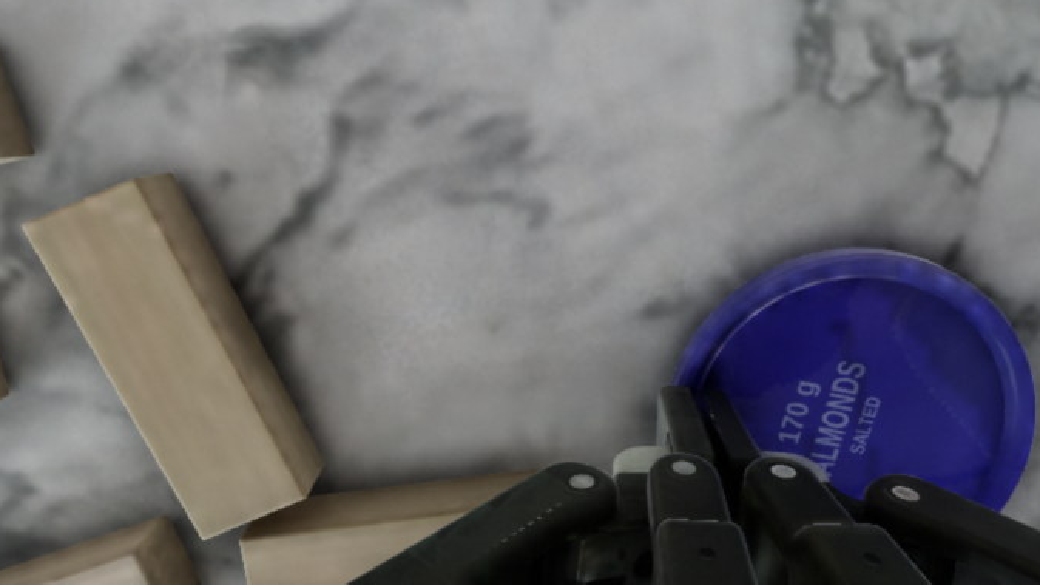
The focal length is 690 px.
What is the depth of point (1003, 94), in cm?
16.3
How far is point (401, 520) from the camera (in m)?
0.15
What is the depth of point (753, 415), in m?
0.17
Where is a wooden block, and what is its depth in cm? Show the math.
Position in the image: (119, 241)
Opposite edges: (94, 194), (262, 515)
Size in the image = sqrt((262 - 94)^2 + (515 - 194)^2) = 362 px
Actual size ≈ 7.5 cm
Distance from the camera = focal length * actual size / size in the image = 690 * 7.5 / 362 = 14.3 cm
